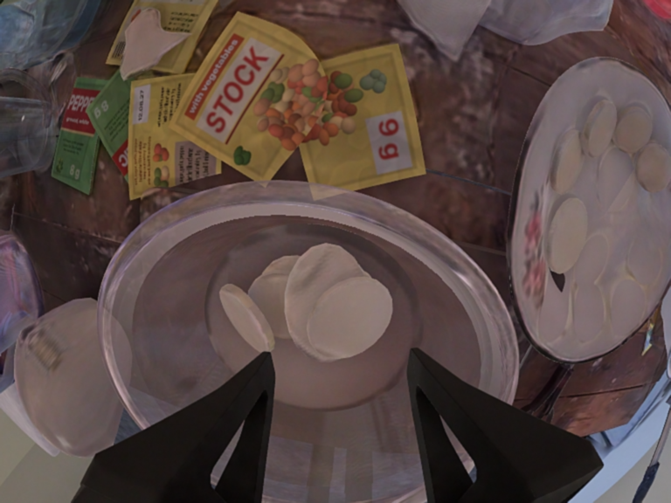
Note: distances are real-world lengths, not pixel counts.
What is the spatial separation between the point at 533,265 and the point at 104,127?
30.5 cm

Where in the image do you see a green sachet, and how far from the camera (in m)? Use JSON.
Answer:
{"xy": [114, 129], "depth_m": 0.155}

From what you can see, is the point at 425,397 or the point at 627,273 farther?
the point at 627,273

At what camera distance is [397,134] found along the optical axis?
15.1cm

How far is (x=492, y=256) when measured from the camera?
16.0cm

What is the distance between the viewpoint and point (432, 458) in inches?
2.93

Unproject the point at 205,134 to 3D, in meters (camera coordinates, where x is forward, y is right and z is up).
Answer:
(0.152, -0.077, 0.070)

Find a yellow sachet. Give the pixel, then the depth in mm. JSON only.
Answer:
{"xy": [176, 158], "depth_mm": 160}

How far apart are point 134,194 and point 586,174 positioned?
31.9cm

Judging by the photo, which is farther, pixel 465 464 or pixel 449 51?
pixel 449 51

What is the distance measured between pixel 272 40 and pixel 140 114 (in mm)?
101

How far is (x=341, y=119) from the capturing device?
15.1cm

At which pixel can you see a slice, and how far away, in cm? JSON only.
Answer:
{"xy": [569, 215], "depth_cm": 14.6}

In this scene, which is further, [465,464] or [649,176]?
[649,176]

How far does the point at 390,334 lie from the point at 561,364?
7.38 inches

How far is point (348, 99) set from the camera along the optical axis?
5.80 inches

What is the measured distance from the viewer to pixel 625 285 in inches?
6.28

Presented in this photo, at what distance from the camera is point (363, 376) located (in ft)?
0.546

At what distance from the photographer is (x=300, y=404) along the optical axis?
17.7 cm

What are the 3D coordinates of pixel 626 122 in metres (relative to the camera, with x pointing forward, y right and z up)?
(0.115, 0.203, 0.090)
